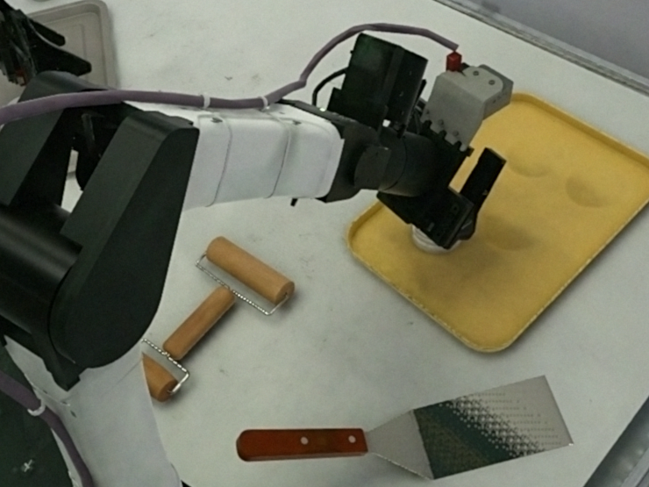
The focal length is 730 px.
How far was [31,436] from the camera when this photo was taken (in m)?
0.730

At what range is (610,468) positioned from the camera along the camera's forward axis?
2.226ft

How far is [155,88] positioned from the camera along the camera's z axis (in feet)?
3.334

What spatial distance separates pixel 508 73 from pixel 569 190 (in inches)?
8.13

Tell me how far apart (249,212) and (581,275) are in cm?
37.9

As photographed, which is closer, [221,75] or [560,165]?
[560,165]

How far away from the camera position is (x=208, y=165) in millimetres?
403

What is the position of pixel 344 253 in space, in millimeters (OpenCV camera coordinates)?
(22, 11, 814)

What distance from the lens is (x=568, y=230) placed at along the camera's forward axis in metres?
0.787

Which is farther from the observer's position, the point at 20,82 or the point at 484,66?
the point at 20,82

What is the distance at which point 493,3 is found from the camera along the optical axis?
102.7cm

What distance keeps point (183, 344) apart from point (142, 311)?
38.3cm

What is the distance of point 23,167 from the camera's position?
1.180 feet

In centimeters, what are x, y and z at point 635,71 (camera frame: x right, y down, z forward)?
(39.3, -21.7, 92.8)

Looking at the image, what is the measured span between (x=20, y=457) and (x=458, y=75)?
0.555 metres

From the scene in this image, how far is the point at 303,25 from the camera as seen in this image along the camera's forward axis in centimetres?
105.3

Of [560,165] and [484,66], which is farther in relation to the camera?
[560,165]
